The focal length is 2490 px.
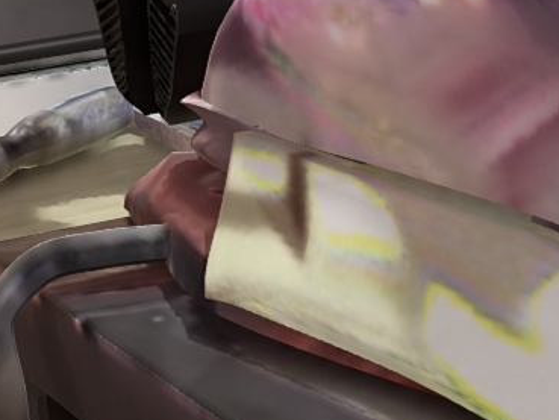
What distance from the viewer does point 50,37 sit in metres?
0.973

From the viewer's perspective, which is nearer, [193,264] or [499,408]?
[499,408]

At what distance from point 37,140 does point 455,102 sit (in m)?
0.395

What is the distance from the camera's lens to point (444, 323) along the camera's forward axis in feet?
1.713

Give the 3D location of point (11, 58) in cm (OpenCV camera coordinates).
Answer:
(-10.4, -5.9, 96.3)

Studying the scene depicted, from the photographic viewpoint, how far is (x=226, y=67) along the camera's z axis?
63.2cm

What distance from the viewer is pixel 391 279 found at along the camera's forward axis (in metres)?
0.540

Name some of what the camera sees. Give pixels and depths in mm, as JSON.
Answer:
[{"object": "screwdriver", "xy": [74, 126], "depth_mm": 930}]

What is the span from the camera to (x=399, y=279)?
0.538 metres

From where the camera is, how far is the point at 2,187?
90.1 cm

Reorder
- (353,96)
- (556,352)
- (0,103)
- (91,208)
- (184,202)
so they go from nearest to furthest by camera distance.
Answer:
1. (556,352)
2. (353,96)
3. (184,202)
4. (91,208)
5. (0,103)

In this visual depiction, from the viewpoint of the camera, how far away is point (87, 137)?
0.937 meters

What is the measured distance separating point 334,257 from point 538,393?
0.078 meters

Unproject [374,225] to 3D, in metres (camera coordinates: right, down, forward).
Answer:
(0.021, 0.003, 0.552)

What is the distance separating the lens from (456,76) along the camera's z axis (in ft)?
1.773

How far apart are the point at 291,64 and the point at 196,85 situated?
0.484ft

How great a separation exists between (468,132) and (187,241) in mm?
106

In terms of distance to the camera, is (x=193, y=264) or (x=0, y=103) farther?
(x=0, y=103)
